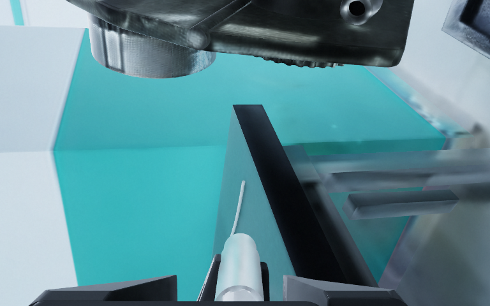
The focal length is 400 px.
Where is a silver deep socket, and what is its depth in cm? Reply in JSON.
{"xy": [236, 285], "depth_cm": 15.7}
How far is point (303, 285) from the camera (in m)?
0.122
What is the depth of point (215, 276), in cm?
19.0
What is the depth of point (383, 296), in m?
0.095
